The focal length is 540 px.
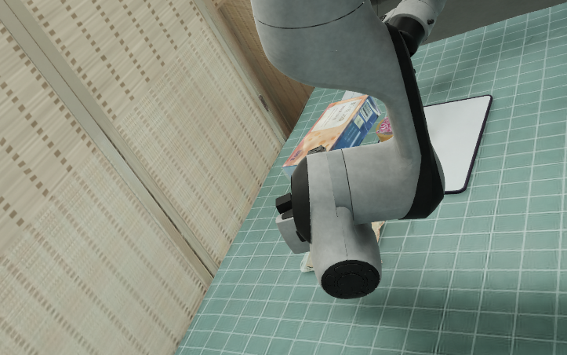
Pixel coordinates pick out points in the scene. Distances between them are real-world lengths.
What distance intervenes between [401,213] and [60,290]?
0.56 m

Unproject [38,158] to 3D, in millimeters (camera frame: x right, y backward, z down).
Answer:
(-408, -856, -32)

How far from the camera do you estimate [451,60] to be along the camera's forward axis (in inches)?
55.57

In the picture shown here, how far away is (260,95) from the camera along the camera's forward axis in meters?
1.44

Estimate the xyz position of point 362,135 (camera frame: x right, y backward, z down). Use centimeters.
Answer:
(14.3, -102.3, -7.8)

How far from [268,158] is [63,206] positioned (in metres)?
0.66

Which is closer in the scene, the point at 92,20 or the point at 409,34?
the point at 92,20

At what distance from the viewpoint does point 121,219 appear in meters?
0.99

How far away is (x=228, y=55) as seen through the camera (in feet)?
4.46

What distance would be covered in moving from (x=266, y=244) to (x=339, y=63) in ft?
2.31

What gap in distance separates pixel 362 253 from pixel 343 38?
10.65 inches

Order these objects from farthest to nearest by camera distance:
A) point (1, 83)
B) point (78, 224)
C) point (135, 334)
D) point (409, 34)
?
1. point (409, 34)
2. point (135, 334)
3. point (78, 224)
4. point (1, 83)

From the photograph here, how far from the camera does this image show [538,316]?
0.78 metres

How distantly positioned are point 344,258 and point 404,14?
68.9 centimetres

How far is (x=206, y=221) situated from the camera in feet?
3.93

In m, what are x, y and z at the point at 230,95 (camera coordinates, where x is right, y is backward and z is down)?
(-0.135, -1.346, -0.206)

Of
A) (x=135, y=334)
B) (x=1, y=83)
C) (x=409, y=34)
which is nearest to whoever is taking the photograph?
(x=1, y=83)

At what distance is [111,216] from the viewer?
0.97 m

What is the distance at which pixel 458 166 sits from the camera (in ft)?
3.51

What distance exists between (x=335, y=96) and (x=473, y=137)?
1.689 ft

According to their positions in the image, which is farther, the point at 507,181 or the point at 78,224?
the point at 507,181

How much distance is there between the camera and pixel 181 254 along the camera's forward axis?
1.11 meters

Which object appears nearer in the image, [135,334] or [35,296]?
[35,296]
